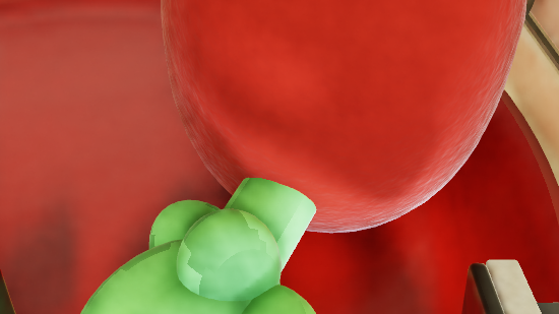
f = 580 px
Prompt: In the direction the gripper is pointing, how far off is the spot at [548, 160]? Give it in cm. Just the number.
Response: 5.8

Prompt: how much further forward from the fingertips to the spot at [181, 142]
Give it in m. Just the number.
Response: 0.073

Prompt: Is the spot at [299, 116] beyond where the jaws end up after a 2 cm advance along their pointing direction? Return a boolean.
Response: false

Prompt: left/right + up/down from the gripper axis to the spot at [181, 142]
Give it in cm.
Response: 2.8 to the left / 1.3 down

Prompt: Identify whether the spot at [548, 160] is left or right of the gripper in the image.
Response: right

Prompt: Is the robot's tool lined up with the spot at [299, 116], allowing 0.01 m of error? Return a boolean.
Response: false

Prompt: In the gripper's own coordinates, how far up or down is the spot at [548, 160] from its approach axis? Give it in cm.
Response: 1.1 down

